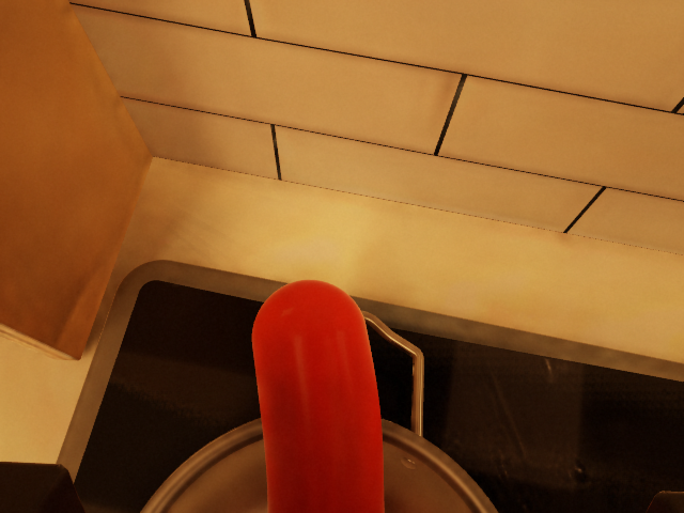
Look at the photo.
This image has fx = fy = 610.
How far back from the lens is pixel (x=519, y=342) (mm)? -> Close to 188 mm.
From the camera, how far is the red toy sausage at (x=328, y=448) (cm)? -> The camera is 12.4 cm from the red toy sausage at (x=328, y=448).
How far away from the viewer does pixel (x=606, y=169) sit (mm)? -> 166 mm or so.
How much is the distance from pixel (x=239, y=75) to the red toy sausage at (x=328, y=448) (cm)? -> Close to 9.7 cm.
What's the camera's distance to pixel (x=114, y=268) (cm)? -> Roughly 20.0 cm.
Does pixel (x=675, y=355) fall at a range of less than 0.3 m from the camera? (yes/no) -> Yes.
